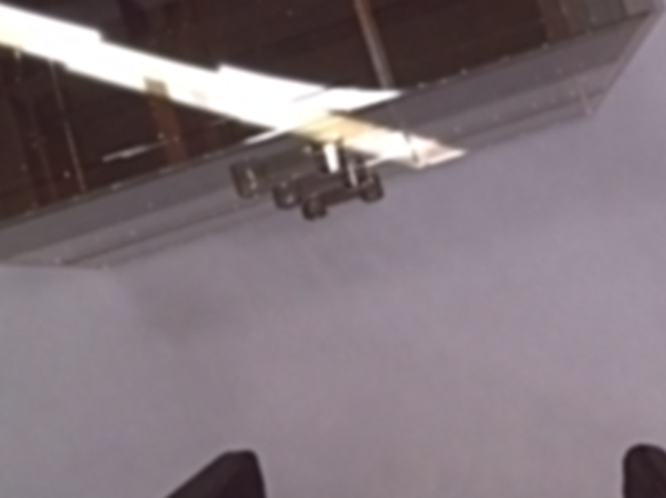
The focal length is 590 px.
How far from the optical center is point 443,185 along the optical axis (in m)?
0.267

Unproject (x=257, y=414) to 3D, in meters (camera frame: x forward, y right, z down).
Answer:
(0.282, -0.030, 0.077)

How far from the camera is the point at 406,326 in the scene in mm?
267

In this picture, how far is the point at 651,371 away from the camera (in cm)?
23.8

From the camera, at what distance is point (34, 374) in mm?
309

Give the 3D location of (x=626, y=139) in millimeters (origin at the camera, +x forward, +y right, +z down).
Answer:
(247, 134, -49)

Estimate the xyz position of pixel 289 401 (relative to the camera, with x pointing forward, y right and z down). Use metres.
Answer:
(0.278, -0.015, 0.071)

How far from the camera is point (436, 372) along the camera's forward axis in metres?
0.262

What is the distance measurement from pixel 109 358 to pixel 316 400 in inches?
3.84

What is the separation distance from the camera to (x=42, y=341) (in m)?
0.309

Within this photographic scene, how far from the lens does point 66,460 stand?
0.993 feet

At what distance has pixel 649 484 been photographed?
0.072 m

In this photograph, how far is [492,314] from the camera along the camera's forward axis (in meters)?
0.257
